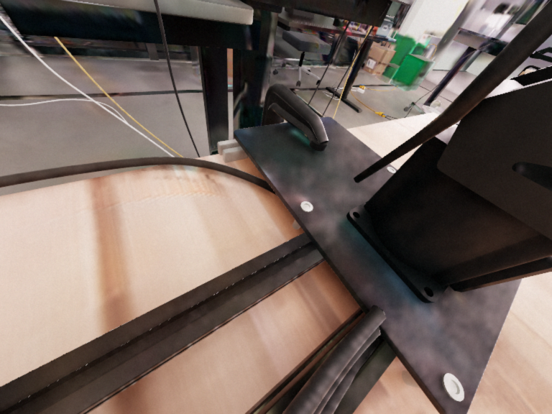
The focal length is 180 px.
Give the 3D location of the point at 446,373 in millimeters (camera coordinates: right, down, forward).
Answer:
(75, 73, 79)

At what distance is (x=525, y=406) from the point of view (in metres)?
0.10

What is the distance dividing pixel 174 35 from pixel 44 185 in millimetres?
1324

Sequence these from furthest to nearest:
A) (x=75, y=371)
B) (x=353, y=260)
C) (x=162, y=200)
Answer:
(x=162, y=200) → (x=353, y=260) → (x=75, y=371)

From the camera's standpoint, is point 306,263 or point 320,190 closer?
point 306,263

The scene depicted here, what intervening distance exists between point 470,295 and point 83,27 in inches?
17.91

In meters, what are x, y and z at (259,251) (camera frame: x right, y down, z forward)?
(-0.012, 0.030, 0.123)

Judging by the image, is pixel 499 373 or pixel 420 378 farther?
pixel 499 373

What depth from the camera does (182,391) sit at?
0.08 metres

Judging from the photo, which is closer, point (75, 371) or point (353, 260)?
point (75, 371)

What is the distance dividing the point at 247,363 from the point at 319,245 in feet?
0.23

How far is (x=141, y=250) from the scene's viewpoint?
0.11 m

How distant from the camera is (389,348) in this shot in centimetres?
8.6

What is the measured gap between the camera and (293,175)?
0.14 meters

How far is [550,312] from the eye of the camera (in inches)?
5.50

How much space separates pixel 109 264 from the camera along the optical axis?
0.10 meters

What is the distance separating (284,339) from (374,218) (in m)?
0.09

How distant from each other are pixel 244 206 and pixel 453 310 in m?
0.14

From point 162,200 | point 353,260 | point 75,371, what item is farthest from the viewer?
point 162,200

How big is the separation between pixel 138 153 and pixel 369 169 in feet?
5.14

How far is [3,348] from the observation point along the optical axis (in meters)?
0.08

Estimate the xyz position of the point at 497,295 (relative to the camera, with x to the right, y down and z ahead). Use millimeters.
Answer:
(134, 54, 109)

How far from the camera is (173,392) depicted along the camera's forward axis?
3.05 inches
